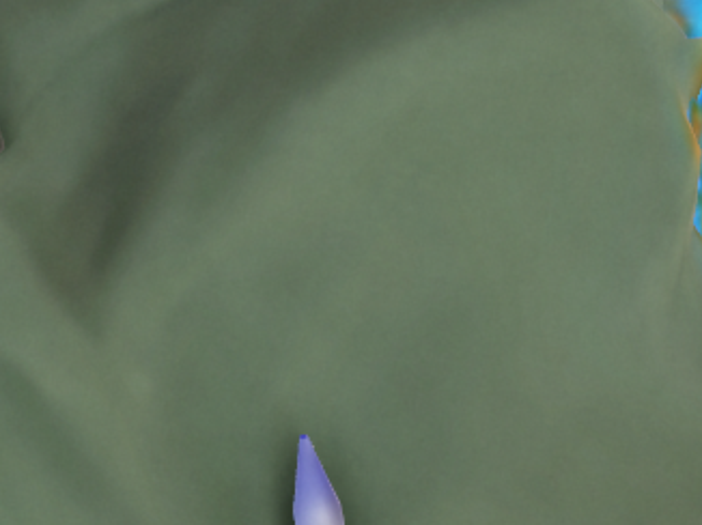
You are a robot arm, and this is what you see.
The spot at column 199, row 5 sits 0.26 m from the camera.
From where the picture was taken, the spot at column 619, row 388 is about 0.26 m away.
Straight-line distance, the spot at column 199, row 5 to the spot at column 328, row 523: 0.11 m.
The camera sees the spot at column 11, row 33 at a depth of 0.26 m.
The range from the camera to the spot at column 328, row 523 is 0.24 m.
